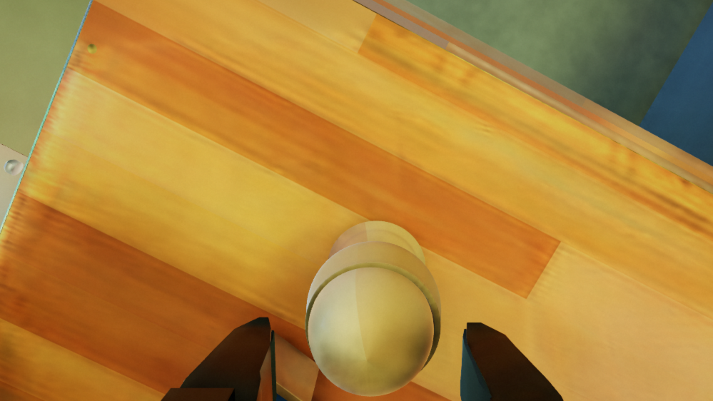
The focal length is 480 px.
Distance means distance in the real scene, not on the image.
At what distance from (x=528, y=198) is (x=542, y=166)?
0.59 inches

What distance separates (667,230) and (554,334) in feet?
0.223

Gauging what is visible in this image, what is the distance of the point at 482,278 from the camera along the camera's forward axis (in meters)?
0.212

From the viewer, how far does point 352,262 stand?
0.514ft

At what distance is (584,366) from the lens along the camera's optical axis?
21.8 cm

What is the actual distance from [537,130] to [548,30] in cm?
57.9

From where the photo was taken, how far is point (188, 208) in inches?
8.43

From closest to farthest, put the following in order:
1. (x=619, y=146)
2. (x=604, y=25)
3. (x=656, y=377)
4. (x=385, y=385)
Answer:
(x=385, y=385) → (x=619, y=146) → (x=656, y=377) → (x=604, y=25)

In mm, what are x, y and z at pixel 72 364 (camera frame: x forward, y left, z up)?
(233, 132, -76)

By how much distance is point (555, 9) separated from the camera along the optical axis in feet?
2.234

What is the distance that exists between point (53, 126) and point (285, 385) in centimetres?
14.7

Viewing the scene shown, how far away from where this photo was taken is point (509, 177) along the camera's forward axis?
0.202m

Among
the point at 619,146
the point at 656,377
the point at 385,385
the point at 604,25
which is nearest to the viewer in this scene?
the point at 385,385

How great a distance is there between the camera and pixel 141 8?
0.648 ft

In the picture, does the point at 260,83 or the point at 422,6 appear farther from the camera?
the point at 422,6

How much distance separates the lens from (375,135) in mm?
202

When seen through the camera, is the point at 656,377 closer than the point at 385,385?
No

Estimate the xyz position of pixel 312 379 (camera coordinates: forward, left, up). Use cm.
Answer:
(21.2, 1.9, -7.8)

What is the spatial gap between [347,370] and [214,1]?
0.499 feet

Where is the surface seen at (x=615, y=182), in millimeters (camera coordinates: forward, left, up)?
(200, -112, 8)

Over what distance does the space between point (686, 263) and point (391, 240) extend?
13.2cm

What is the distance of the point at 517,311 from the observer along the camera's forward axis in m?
0.215

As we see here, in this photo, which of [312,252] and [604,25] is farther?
[604,25]
